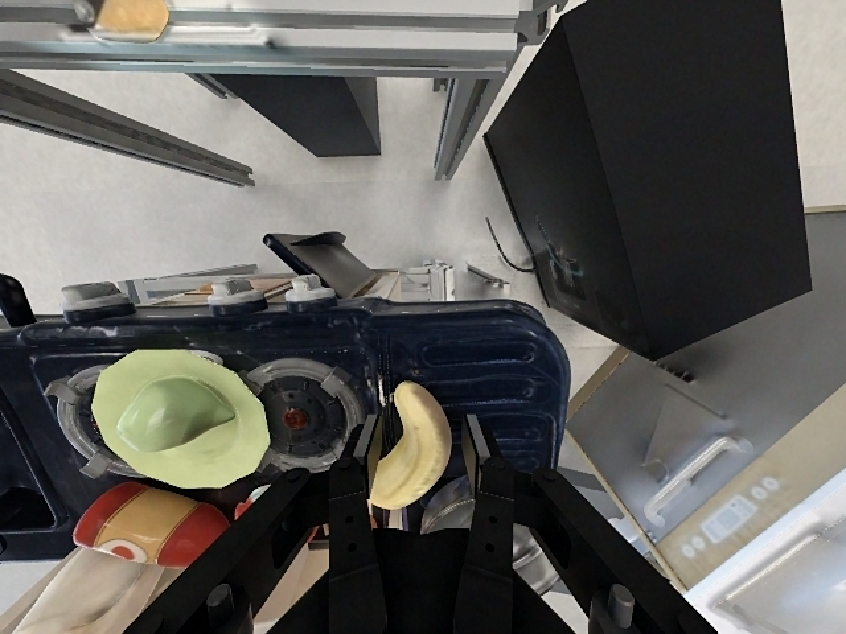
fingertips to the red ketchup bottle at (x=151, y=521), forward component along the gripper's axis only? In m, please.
~0.006 m
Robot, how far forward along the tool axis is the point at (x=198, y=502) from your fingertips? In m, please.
~0.027 m
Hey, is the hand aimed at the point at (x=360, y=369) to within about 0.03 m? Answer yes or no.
no
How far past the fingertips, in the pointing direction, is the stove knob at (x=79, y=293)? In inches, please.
~1.1 in
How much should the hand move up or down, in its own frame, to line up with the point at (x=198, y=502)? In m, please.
down 0.072 m
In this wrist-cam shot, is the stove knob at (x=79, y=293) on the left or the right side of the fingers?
left
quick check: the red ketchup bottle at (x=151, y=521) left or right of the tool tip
left
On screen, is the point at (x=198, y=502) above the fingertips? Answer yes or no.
no
